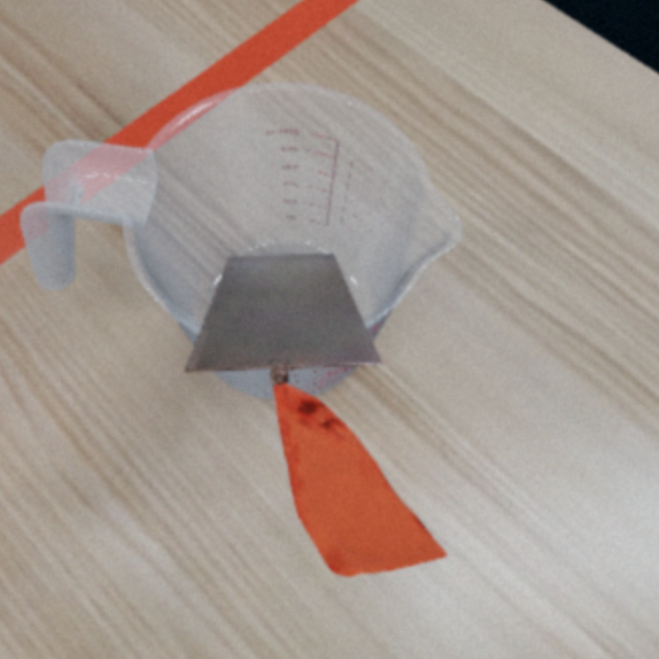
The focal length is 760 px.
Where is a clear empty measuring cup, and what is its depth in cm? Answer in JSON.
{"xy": [271, 182], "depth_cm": 29.0}
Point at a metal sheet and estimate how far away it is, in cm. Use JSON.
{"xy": [309, 327], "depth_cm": 20.1}
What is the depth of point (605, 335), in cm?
30.3
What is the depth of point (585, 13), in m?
0.651
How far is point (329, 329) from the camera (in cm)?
19.9
